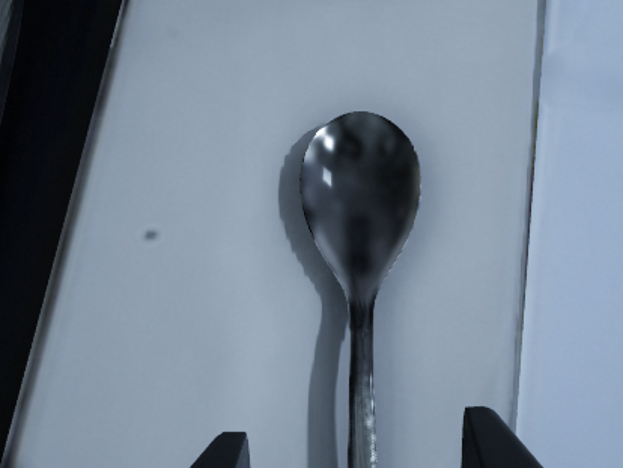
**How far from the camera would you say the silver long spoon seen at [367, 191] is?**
231 mm

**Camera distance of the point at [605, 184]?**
230 mm

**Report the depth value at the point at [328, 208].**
228 mm

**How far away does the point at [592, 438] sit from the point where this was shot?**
209 mm

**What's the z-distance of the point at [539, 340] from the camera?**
217 mm

